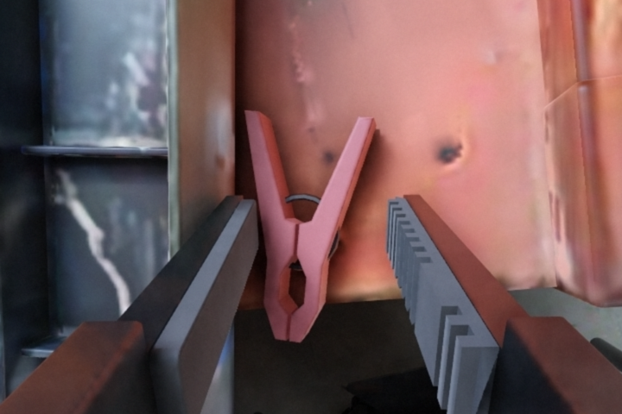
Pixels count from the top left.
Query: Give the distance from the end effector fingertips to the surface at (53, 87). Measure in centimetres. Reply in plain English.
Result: Distance from the fingertips to the surface at (53, 87): 7.4 cm.
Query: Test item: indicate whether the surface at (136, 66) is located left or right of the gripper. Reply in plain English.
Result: Relative to the gripper, the surface at (136, 66) is on the left.
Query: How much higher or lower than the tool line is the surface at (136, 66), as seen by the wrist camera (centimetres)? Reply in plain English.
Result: Looking through the wrist camera, the vertical separation between the gripper's forward line and the surface at (136, 66) is 3.3 cm up.
